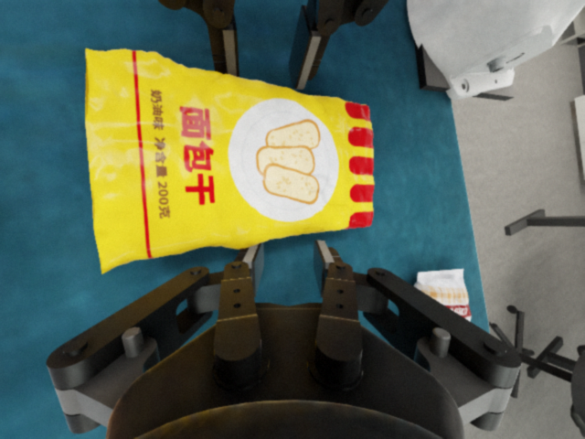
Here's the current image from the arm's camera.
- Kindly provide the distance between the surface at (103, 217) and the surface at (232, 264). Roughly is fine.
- 6 cm
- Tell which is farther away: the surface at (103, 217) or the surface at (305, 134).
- the surface at (305, 134)
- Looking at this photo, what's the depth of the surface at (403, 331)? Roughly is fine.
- 9 cm
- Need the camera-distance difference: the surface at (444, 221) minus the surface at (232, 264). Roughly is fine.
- 17 cm
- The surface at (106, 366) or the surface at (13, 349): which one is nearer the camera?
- the surface at (106, 366)
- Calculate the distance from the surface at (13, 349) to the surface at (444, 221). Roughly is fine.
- 39 cm
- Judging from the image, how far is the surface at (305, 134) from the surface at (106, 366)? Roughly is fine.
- 14 cm
